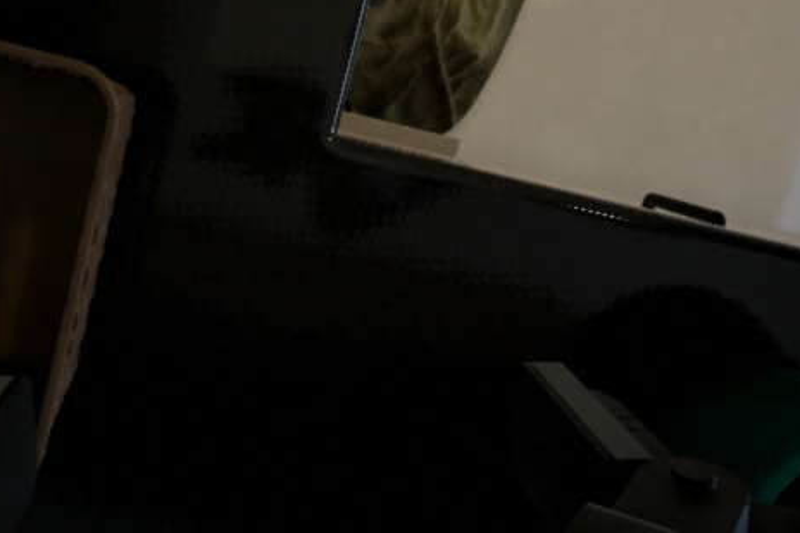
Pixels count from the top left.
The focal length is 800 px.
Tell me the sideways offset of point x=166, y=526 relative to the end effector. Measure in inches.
left: 2.2
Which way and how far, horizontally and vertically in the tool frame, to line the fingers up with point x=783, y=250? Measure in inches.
right: 10.9, down: 1.6
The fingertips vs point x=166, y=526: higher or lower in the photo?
higher
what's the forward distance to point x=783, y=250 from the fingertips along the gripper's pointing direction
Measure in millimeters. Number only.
274
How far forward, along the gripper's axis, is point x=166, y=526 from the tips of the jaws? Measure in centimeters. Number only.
27.0
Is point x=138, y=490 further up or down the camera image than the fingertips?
down
